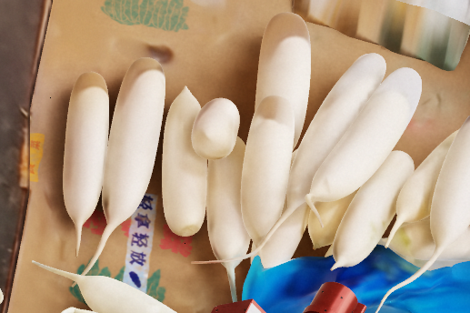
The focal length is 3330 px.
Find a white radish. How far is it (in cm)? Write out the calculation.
Position in the image: (135, 171)
Opposite edges: (105, 164), (151, 173)
Size in pixels = sqrt((151 - 105)**2 + (173 - 164)**2) = 47 px
Real size ~ 6.6 cm
Depth = focal length * real size / size in pixels = 3330 * 6.6 / 47 = 467.6 cm
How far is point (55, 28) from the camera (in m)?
4.835
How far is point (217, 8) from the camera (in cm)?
488.7
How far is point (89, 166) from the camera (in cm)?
465.1
